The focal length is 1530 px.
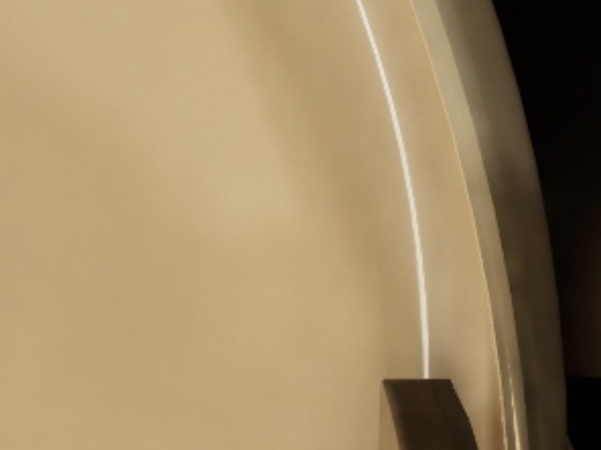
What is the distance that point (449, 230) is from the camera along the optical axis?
0.17m

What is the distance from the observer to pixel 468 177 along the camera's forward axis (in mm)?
124

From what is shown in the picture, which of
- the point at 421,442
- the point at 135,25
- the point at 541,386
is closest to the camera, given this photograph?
the point at 541,386

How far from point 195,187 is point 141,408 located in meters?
0.03

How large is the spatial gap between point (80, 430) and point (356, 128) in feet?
0.19

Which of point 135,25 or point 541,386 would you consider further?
point 135,25

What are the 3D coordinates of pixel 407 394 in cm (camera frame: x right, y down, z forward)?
(1.1, 1.8, 16.3)

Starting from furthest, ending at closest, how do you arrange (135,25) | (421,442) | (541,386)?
(135,25), (421,442), (541,386)

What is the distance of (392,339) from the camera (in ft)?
0.60

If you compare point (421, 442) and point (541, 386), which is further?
point (421, 442)

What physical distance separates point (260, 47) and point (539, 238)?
0.06 metres

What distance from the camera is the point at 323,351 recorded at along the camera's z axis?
0.613 ft

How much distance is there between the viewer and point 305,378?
0.619 feet

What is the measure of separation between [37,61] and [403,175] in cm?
5.0

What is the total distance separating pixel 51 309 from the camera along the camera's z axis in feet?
0.66

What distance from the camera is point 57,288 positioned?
0.20m

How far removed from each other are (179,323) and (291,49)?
39 mm

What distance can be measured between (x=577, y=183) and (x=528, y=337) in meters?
0.11

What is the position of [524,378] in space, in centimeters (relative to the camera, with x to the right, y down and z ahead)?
(1.8, 1.3, 12.7)

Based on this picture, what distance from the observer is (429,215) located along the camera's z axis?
175 mm

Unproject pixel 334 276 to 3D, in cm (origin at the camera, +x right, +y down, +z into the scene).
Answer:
(0.4, 0.6, 18.4)

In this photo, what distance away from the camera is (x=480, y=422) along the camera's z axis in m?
0.17
